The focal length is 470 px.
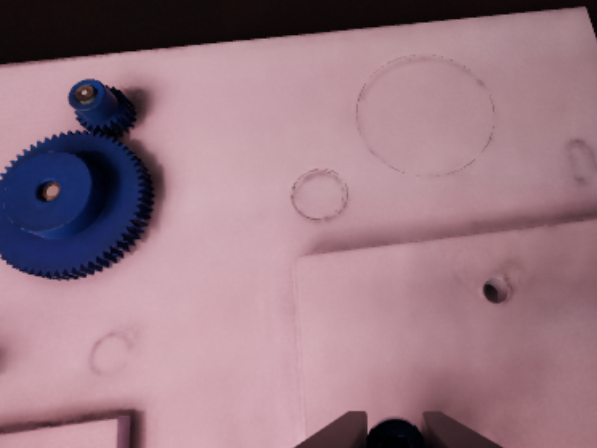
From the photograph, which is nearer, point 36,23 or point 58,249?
point 58,249

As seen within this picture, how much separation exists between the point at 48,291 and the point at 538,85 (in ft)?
0.75

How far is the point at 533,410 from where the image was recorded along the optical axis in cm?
15.3

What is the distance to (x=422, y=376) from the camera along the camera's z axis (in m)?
0.16

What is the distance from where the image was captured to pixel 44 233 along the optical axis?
7.66 inches

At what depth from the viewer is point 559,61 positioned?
0.659 ft

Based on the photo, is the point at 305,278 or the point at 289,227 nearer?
the point at 305,278

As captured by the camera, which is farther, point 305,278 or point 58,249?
point 58,249

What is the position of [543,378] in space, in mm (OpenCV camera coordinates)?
(86, 54, 155)

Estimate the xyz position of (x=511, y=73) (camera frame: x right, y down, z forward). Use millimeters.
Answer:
(100, -71, 203)

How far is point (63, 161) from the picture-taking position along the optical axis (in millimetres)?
200

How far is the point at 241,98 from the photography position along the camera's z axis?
0.22m

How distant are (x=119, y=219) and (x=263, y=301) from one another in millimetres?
66

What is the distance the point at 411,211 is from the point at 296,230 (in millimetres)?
49

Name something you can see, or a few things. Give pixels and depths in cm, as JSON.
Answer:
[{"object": "small blue gear", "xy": [109, 109], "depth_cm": 21.2}, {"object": "blue disc", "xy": [82, 162], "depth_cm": 19.8}]

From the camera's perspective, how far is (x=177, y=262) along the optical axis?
0.20m

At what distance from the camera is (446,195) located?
0.631ft

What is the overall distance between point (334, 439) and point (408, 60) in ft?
0.59
